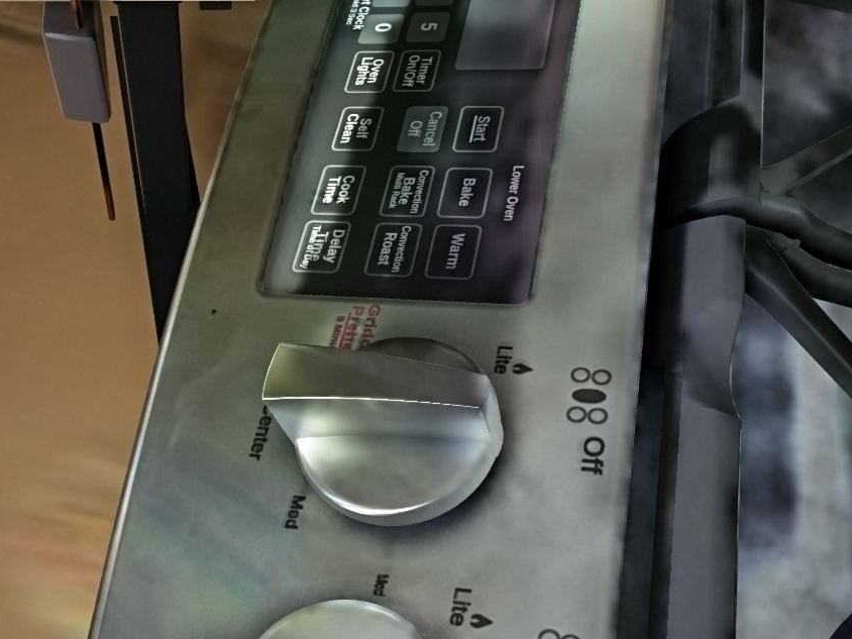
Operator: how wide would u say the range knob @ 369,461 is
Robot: Probably around 5.5 centimetres.
